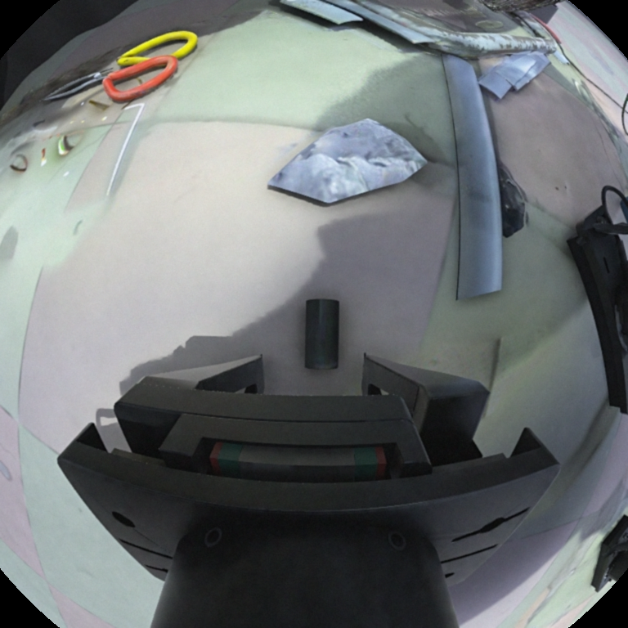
Question: Along whichever side is longest, how long is the small black cylinder at pixel (323, 311)?
Answer: Approx. 3.6 cm

Question: What width must the gripper clear to close on the small black cylinder at pixel (323, 311)?
Answer: Approx. 1.8 cm

Question: From this vantage point, how far off is the scissors at pixel (134, 69)?
Answer: Approx. 16.1 cm

